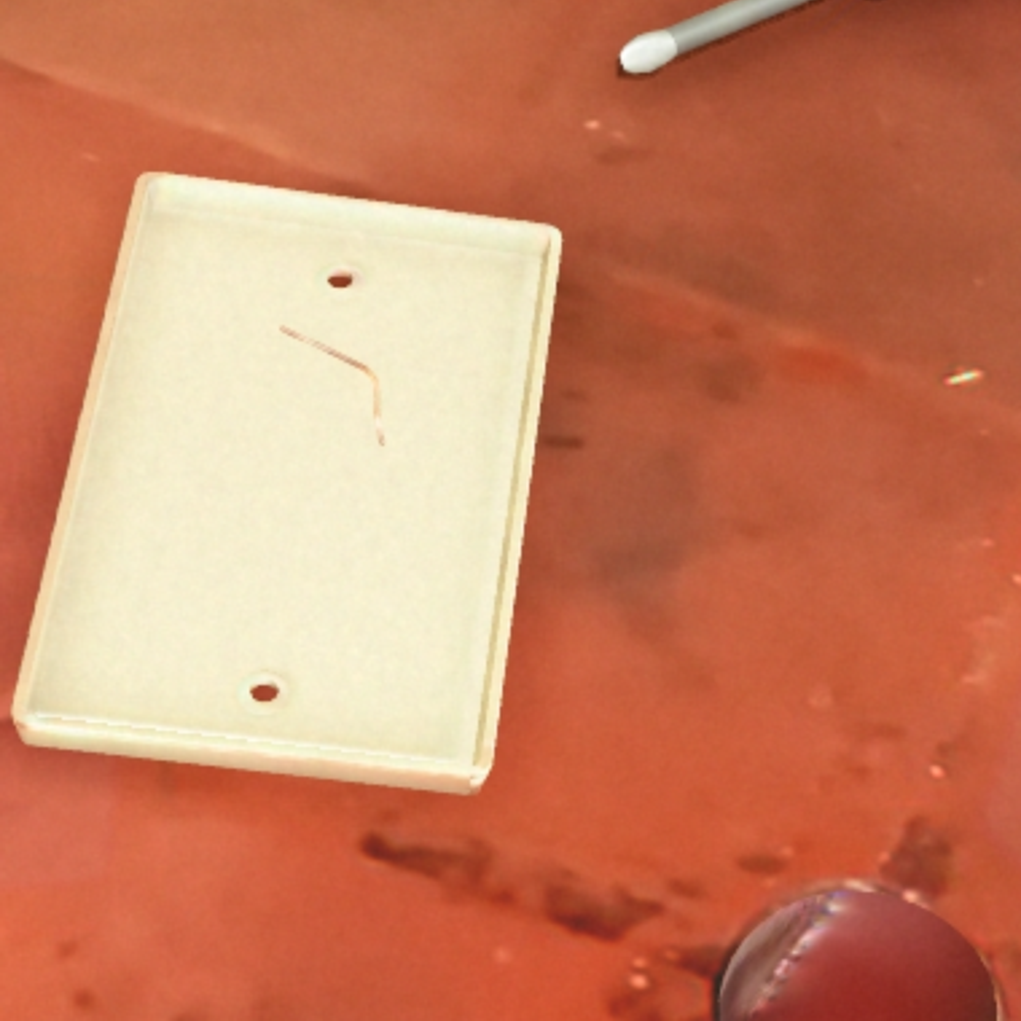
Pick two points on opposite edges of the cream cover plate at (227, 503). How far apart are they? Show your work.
True span ≈ 7.2 cm
Edges: (70, 455), (524, 515)
Span in pixels = √((524 − 70)² + (515 − 455)²) = 458 px
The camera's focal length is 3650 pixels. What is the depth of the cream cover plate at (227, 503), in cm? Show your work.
Depth = focal length × true span / span in pixels = 3650 × 7.2 / 458 = 57.4 cm
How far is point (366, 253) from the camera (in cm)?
61.9
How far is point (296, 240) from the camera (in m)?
0.618
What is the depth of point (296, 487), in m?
0.586
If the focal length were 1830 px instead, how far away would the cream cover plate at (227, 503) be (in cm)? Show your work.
Depth = focal length × true span / span in pixels = 1830 × 7.2 / 458 = 28.8 cm
